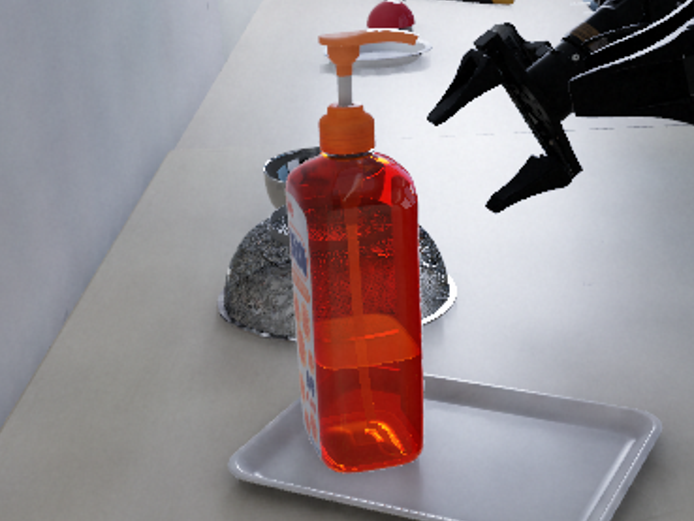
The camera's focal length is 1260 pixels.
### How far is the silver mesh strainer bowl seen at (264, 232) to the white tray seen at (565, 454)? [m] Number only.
0.384

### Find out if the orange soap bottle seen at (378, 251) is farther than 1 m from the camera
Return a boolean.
false

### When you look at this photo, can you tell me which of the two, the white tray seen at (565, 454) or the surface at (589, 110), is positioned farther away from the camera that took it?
white tray seen at (565, 454)

